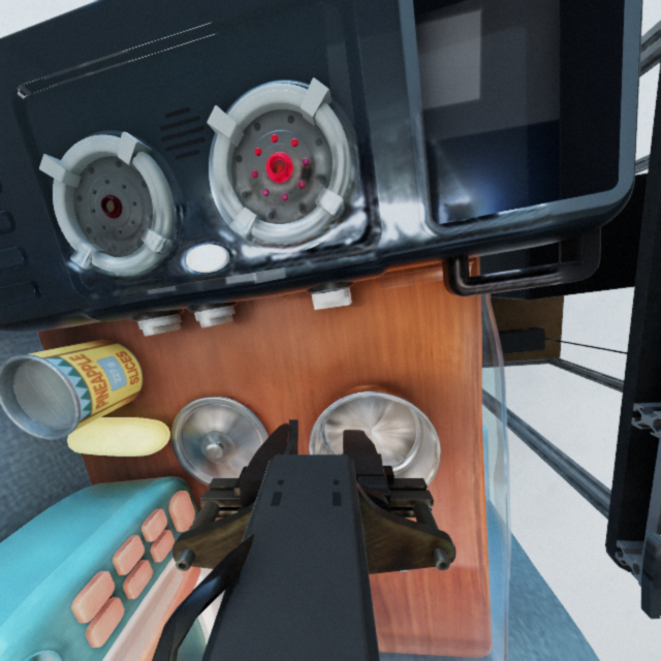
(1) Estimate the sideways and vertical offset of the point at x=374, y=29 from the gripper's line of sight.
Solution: 2.9 centimeters to the right and 22.1 centimeters up
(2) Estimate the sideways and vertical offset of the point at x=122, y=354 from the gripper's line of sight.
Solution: 17.9 centimeters to the left and 3.2 centimeters up
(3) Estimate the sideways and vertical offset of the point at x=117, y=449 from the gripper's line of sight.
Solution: 17.6 centimeters to the left and 4.4 centimeters down
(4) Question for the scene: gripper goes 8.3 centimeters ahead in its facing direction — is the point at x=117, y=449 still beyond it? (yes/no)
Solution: no
